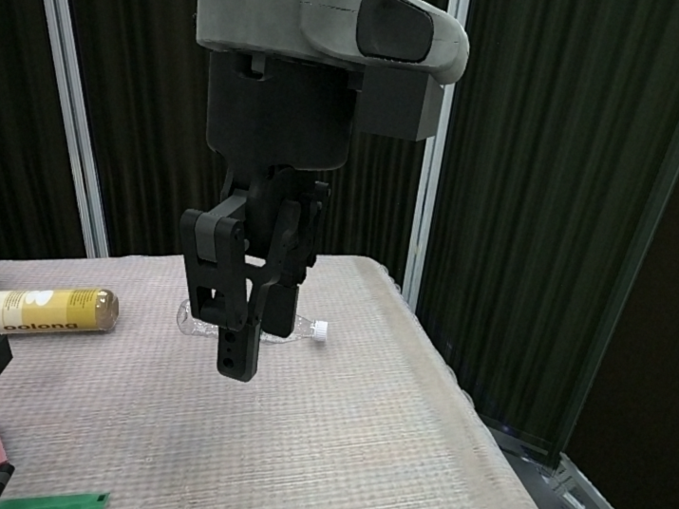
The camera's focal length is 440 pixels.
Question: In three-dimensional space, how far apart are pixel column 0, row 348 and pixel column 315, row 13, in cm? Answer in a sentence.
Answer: It's about 38.3 cm.

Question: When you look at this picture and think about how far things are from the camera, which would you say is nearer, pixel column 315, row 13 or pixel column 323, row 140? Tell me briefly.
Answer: Pixel column 315, row 13, by the look of it.

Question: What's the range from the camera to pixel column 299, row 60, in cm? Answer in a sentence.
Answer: I'd estimate 19.3 cm.

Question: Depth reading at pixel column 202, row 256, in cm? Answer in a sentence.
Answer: I'd say 19.3 cm.

